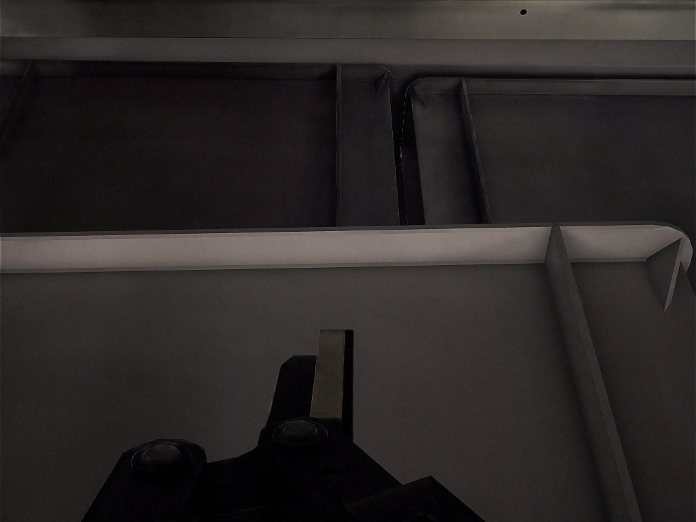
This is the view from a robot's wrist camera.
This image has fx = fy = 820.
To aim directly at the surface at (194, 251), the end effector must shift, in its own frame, down.
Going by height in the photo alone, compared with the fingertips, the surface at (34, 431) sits lower.
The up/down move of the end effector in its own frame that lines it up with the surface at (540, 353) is 1.6 inches down.
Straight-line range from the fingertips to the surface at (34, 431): 6.3 inches.
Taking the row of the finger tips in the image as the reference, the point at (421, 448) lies below it.
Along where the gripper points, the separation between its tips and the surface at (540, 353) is 3.8 inches.
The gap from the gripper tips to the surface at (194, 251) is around 6.2 inches.
